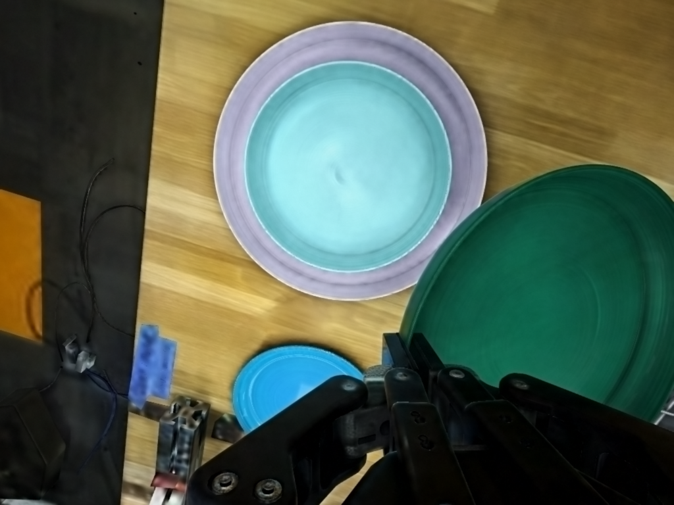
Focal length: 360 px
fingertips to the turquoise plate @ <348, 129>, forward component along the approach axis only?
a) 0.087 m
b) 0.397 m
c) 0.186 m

c

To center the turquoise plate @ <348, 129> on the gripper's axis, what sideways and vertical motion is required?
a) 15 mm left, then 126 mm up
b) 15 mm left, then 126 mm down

a

